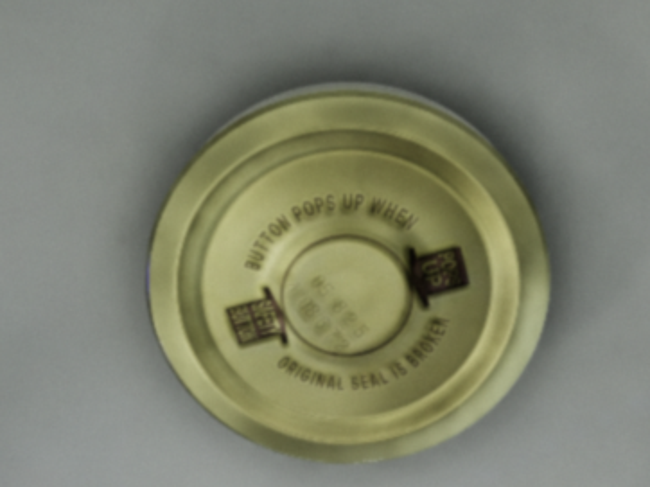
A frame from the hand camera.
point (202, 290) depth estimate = 11.1 cm.
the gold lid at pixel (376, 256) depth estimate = 10.8 cm.
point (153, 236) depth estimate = 10.7 cm.
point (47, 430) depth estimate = 13.3 cm.
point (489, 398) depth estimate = 11.5 cm.
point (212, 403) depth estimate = 11.7 cm.
